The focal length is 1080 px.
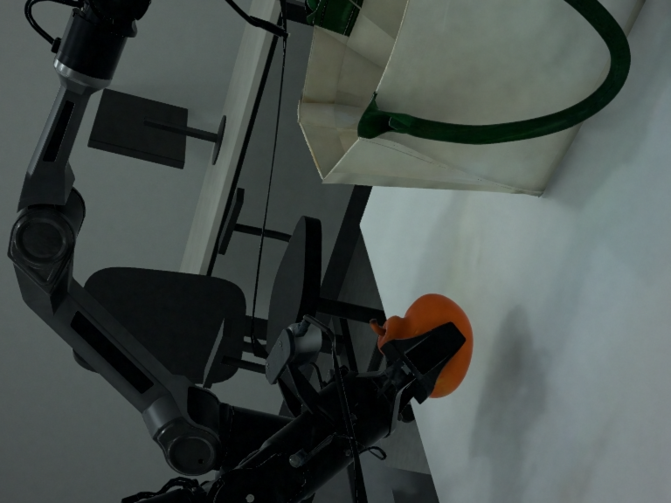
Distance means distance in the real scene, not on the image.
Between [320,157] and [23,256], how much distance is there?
1.183 ft

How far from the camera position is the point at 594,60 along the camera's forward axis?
0.88 meters

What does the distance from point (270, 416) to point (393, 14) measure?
504 mm

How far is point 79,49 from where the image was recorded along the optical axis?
100.9cm

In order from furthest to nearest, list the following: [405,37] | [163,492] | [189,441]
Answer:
[189,441] → [163,492] → [405,37]

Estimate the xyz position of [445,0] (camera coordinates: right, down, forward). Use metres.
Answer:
(0.078, -0.179, 0.769)

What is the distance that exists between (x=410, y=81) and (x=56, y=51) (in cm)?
39.6

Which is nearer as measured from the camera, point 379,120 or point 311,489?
point 379,120

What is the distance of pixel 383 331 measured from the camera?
3.077 ft

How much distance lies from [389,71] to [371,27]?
0.492ft

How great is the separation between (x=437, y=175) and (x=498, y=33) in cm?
13.1

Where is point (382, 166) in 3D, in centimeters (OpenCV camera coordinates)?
(3.7, -6.7, 85.4)

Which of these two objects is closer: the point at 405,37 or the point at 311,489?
the point at 405,37

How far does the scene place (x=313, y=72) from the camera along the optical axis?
0.92 meters

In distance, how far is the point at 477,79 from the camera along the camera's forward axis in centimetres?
83.3

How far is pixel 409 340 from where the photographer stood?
886 mm

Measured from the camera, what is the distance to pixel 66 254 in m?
1.06

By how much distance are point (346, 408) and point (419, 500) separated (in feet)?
0.98

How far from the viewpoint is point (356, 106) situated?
0.95 meters

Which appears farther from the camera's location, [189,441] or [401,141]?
[189,441]

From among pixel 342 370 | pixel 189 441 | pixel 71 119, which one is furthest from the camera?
pixel 189 441

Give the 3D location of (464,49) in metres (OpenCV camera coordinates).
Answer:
(0.096, -0.151, 0.807)

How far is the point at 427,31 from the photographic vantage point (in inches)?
30.54
